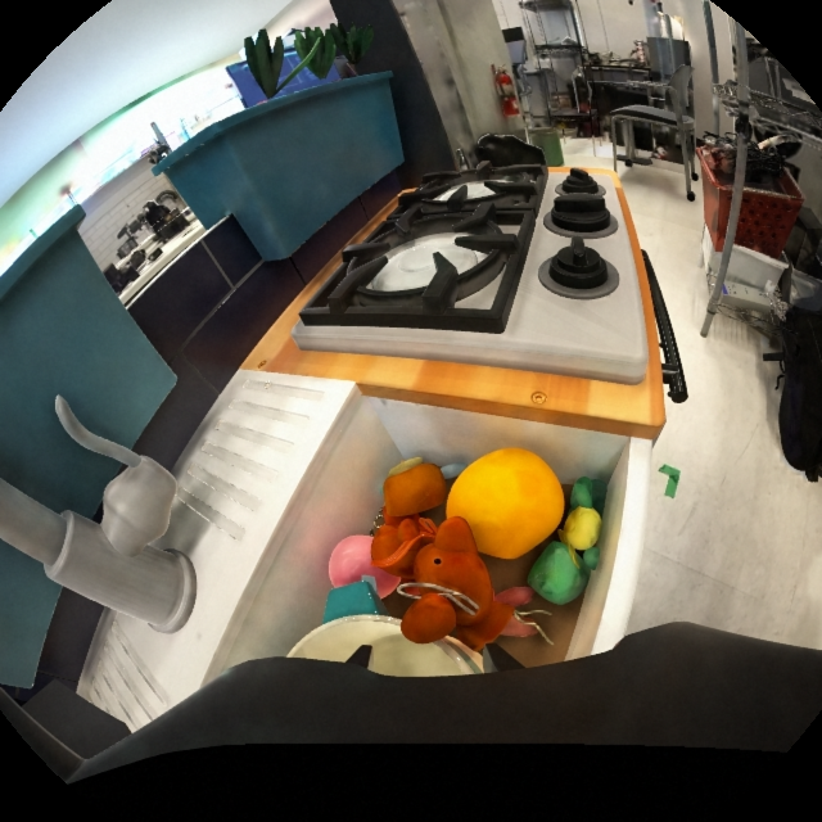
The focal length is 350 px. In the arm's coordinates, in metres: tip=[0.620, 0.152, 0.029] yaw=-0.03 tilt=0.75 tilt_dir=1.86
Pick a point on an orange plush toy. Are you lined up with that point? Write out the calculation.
Orange plush toy: at (446, 586)
Going straight down, the gripper lands at: (460, 649)
Gap right in the picture ~ 0.004 m
Gap up in the picture ~ 0.031 m
Picture right, in the arm's axes = (cos(yaw), sin(yaw)) = (cos(-0.03), sin(-0.03)) = (1.000, -0.030)
Picture up, in the arm's axes = (-sin(yaw), cos(yaw)) = (0.030, 1.000)
Move = gap right * picture right + gap up * picture up = 0.004 * (1.000, -0.030) + 0.031 * (0.030, 1.000) = (0.005, 0.031) m
Goal = tip + move = (0.620, 0.152) + (0.005, 0.031) = (0.625, 0.183) m
Length of the move = sqrt(0.005**2 + 0.031**2) = 0.031 m
Lined up (within 0.02 m)? 0.031 >= 0.02, so no
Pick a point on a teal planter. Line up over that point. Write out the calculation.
Teal planter: at (269, 166)
Going straight down, the gripper lands at: (460, 649)
Gap right in the picture ~ -0.072 m
Gap up in the picture ~ 0.255 m
Picture right, in the arm's axes = (cos(yaw), sin(yaw)) = (cos(-0.03), sin(-0.03)) = (1.000, -0.030)
Picture up, in the arm's axes = (-sin(yaw), cos(yaw)) = (0.030, 1.000)
Move = gap right * picture right + gap up * picture up = -0.072 * (1.000, -0.030) + 0.255 * (0.030, 1.000) = (-0.064, 0.257) m
Goal = tip + move = (0.620, 0.152) + (-0.064, 0.257) = (0.556, 0.409) m
Length of the move = sqrt((-0.064)**2 + 0.257**2) = 0.265 m
Already lined up (within 0.02 m)? 0.265 >= 0.02, so no
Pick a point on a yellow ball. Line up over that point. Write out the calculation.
Yellow ball: at (489, 489)
Going straight down, the gripper lands at: (460, 649)
Gap right in the picture ~ 0.028 m
Gap up in the picture ~ 0.075 m
Picture right, in the arm's axes = (cos(yaw), sin(yaw)) = (cos(-0.03), sin(-0.03)) = (1.000, -0.030)
Picture up, in the arm's axes = (-sin(yaw), cos(yaw)) = (0.030, 1.000)
Move = gap right * picture right + gap up * picture up = 0.028 * (1.000, -0.030) + 0.075 * (0.030, 1.000) = (0.030, 0.074) m
Goal = tip + move = (0.620, 0.152) + (0.030, 0.074) = (0.650, 0.226) m
Length of the move = sqrt(0.030**2 + 0.074**2) = 0.080 m
Already lined up (within 0.02 m)? 0.080 >= 0.02, so no
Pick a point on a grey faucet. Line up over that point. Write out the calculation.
Grey faucet: at (136, 570)
Going straight down, the gripper lands at: (460, 649)
Gap right in the picture ~ -0.128 m
Gap up in the picture ~ 0.018 m
Picture right, in the arm's axes = (cos(yaw), sin(yaw)) = (cos(-0.03), sin(-0.03)) = (1.000, -0.030)
Picture up, in the arm's axes = (-sin(yaw), cos(yaw)) = (0.030, 1.000)
Move = gap right * picture right + gap up * picture up = -0.128 * (1.000, -0.030) + 0.018 * (0.030, 1.000) = (-0.127, 0.022) m
Goal = tip + move = (0.620, 0.152) + (-0.127, 0.022) = (0.493, 0.174) m
Length of the move = sqrt((-0.127)**2 + 0.022**2) = 0.129 m
Already lined up (within 0.02 m)? 0.129 >= 0.02, so no
